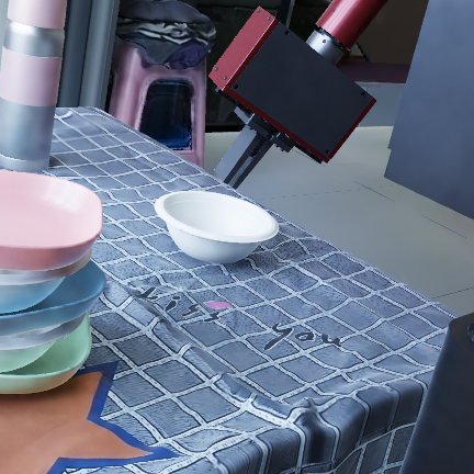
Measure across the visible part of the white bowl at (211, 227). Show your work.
Actual size ≈ 11.6 cm
Edge pixels: (161, 217), (269, 239)
Size in pixels = sqrt((269 - 161)^2 + (239 - 217)^2) = 110 px
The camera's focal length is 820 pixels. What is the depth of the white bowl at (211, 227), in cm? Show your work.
Distance from the camera = focal length * actual size / size in pixels = 820 * 11.6 / 110 = 86.5 cm
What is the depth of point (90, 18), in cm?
229.6
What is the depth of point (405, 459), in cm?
37.7
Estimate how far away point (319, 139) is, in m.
0.84
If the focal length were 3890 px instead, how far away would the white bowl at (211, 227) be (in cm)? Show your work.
Distance from the camera = focal length * actual size / size in pixels = 3890 * 11.6 / 110 = 410.2 cm
